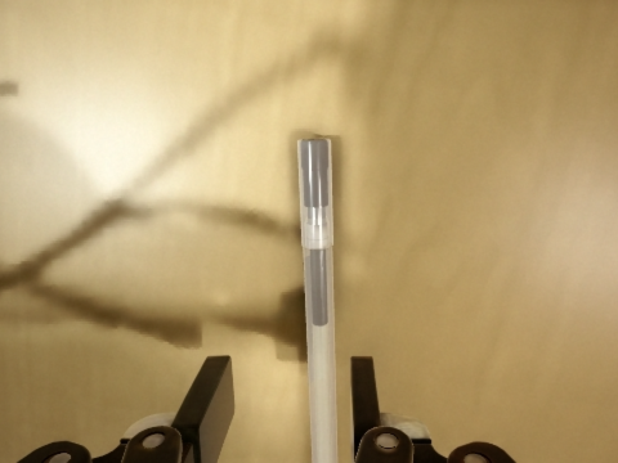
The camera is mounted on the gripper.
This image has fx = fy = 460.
Looking through the camera, the pen at (325,449) is about 17.7 cm away.
Of the point at (453,121) and the point at (358,403), the one nearer the lens is the point at (358,403).
The distance separating the pen at (325,449) and the point at (453,121) is roughly 12.9 cm.
